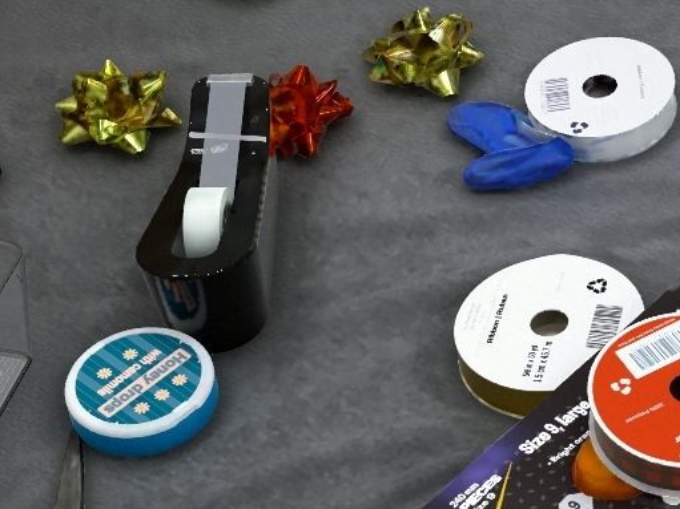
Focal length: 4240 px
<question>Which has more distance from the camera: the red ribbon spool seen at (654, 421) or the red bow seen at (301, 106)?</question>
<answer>red bow</answer>
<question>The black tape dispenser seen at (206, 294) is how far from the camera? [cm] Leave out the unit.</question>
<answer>220</answer>
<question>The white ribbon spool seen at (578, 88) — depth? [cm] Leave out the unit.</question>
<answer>232</answer>
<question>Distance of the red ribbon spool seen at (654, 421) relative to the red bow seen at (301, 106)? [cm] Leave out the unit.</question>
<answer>40</answer>
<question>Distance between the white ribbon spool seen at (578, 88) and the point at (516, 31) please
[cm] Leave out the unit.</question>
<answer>9</answer>
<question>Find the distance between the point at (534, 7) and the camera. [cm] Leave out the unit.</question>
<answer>241</answer>
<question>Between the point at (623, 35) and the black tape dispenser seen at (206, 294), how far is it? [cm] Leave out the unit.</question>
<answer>32</answer>
